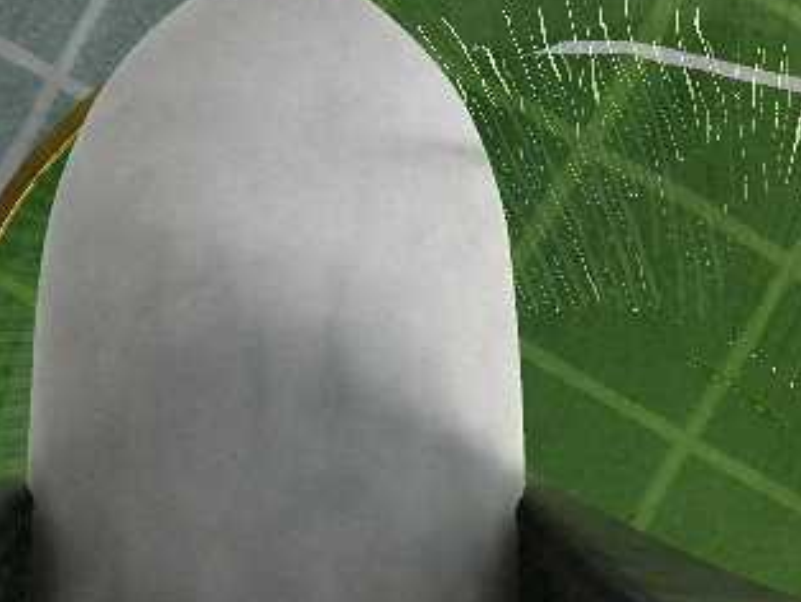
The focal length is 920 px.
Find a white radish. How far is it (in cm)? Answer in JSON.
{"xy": [230, 580], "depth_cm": 8.1}
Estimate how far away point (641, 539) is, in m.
0.083
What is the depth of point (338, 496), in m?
0.082
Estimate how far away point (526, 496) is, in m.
0.096
